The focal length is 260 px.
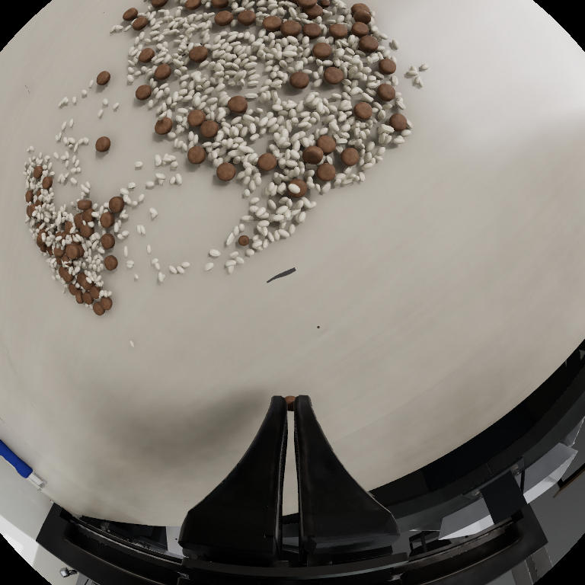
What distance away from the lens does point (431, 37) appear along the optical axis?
6.3 cm

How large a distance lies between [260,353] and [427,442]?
0.528 ft

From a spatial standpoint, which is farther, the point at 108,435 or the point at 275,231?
the point at 108,435

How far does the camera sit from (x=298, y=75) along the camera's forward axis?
0.073 m

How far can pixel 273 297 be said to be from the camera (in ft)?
0.378

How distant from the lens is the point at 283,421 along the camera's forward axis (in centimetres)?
9.0

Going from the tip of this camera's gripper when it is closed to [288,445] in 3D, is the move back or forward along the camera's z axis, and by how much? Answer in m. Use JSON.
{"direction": "forward", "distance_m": 0.053}

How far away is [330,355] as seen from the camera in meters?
0.128

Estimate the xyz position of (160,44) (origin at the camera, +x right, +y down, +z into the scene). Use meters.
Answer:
(-0.057, -0.106, 0.065)

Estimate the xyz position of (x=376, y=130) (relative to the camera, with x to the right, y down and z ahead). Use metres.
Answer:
(0.033, -0.063, 0.085)

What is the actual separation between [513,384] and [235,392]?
208 millimetres

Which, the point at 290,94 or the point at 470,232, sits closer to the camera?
the point at 290,94

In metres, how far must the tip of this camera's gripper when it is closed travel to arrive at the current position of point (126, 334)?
0.099

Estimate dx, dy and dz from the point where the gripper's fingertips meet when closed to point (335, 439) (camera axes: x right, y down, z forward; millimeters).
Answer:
(30, 48, 49)

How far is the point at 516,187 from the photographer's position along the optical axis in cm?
8.9

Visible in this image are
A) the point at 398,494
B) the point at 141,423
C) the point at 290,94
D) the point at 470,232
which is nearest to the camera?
the point at 290,94

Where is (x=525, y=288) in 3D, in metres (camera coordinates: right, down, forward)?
(0.138, -0.002, 0.111)

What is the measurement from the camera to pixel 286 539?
21.4cm

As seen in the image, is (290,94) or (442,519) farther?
(442,519)

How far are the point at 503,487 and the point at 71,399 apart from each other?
437mm

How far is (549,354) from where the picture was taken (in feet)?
0.440

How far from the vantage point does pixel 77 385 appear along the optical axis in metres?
0.150

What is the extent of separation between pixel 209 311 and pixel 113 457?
0.247 metres

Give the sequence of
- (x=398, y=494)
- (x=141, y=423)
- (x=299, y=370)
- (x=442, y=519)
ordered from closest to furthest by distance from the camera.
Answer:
(x=299, y=370) → (x=141, y=423) → (x=398, y=494) → (x=442, y=519)

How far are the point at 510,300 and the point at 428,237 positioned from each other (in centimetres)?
7.4

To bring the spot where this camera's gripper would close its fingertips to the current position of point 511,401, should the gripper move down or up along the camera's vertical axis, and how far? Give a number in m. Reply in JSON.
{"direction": "down", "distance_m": 0.040}

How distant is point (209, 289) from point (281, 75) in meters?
0.095
